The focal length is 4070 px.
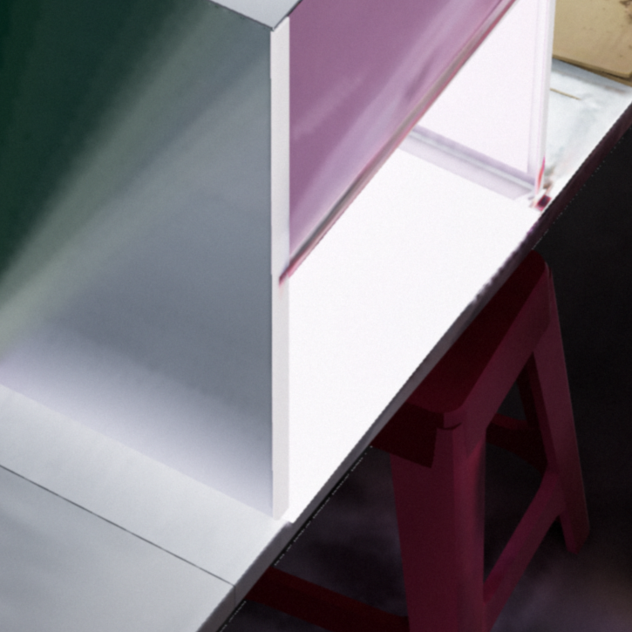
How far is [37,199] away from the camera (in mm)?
3275

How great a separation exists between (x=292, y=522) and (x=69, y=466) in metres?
0.197

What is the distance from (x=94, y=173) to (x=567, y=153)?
613 mm

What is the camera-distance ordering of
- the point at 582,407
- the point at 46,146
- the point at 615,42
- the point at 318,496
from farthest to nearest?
the point at 582,407 > the point at 615,42 > the point at 318,496 > the point at 46,146

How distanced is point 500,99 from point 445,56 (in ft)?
0.967

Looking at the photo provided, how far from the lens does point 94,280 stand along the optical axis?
330.6cm

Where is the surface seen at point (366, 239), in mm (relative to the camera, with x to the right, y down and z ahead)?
(45, -68, 3599)

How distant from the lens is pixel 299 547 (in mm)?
4368

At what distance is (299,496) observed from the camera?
134.07 inches

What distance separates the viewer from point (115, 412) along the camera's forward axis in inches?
134.46

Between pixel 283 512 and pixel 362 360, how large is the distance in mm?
183

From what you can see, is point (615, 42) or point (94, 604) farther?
point (615, 42)

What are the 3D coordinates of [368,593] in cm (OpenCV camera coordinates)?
(5.6, 29.5, 432.8)

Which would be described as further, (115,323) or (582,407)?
(582,407)

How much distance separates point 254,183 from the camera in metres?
3.106

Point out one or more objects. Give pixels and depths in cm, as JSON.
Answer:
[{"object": "red stool", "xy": [435, 539], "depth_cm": 400.4}, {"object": "large box", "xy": [278, 256], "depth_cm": 315.2}]

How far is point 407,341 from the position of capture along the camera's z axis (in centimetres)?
352.1

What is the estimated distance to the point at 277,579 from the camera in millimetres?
4154
